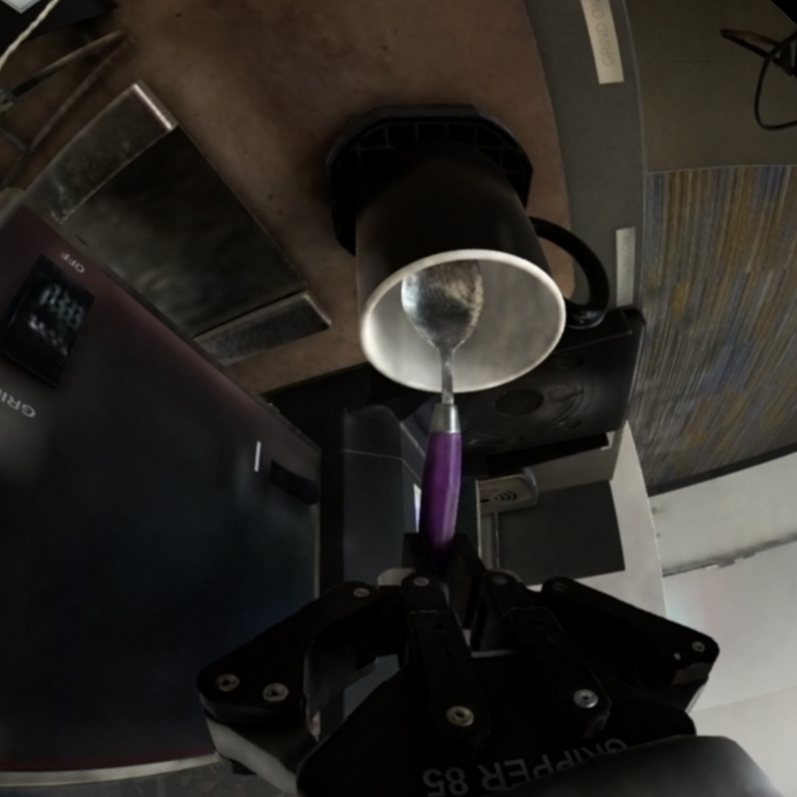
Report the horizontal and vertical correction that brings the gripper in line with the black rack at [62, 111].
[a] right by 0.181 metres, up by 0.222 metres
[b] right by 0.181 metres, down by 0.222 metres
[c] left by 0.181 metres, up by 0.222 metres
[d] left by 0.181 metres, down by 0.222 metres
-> c
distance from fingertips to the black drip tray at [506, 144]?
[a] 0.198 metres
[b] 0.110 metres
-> a
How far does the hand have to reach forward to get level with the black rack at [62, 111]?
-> 0.011 metres
